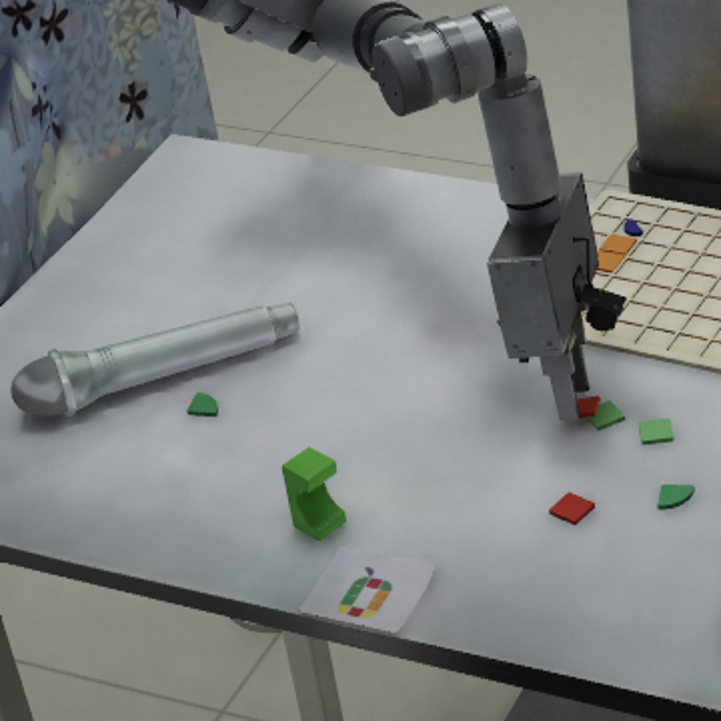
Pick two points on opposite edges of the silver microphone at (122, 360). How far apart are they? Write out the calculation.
True size ≈ 24.0 cm
Edges: (12, 400), (284, 302)
Apparent size = √((284 − 12)² + (400 − 302)²) = 289 px
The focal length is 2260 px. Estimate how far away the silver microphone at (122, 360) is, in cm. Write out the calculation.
Depth = focal length × true size ÷ apparent size = 2260 × 24.0 ÷ 289 = 187.7 cm
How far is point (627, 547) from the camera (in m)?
1.688
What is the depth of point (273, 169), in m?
2.167
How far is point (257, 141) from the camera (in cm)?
369.1
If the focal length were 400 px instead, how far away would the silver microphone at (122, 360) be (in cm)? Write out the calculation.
Depth = focal length × true size ÷ apparent size = 400 × 24.0 ÷ 289 = 33.2 cm
